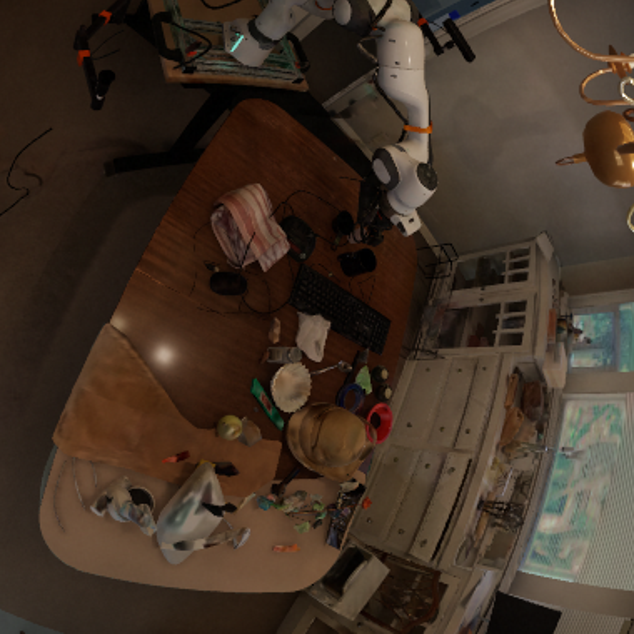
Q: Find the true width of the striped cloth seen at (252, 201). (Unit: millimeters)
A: 165mm
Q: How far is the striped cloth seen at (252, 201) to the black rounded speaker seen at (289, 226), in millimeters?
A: 157mm
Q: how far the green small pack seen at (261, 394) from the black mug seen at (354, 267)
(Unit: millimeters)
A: 512mm
